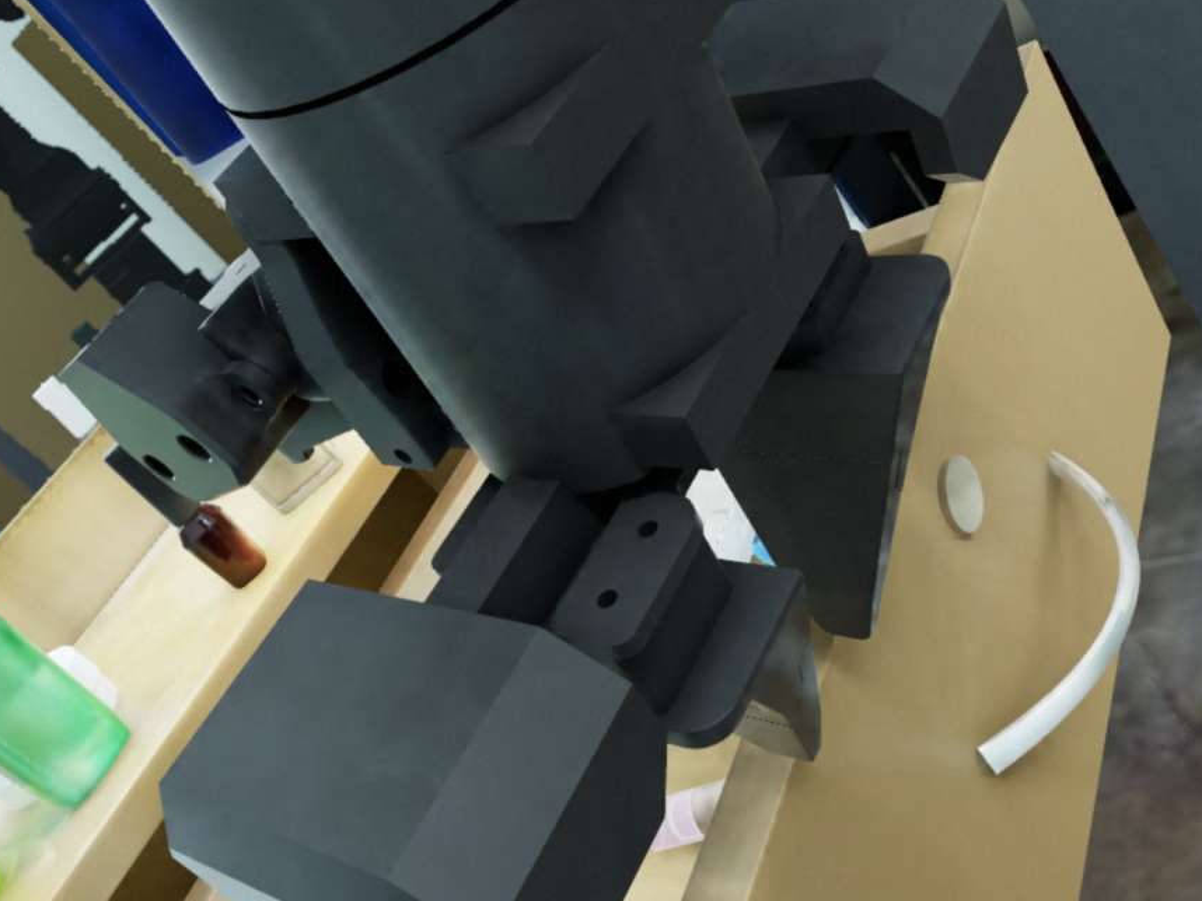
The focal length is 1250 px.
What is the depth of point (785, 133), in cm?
21.1
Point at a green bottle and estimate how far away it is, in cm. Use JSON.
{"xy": [27, 706], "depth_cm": 40.1}
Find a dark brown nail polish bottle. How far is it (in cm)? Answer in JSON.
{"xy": [238, 555], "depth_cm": 45.3}
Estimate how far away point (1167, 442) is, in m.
1.14
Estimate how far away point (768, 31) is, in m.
0.23
